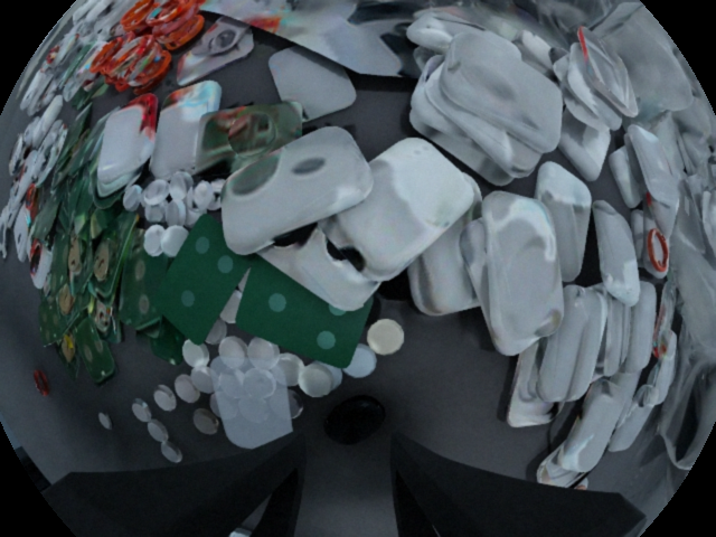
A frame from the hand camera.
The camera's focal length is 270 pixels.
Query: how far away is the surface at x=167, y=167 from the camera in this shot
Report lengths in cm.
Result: The depth is 9 centimetres.
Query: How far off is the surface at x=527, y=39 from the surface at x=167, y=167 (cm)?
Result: The distance is about 20 centimetres.
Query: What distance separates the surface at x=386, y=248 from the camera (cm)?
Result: 8 centimetres, roughly.
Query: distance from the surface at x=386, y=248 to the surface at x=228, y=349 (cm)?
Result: 7 centimetres or so.
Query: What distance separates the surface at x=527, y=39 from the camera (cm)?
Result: I'd say 9 centimetres.
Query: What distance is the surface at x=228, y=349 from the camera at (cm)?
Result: I'd say 9 centimetres.
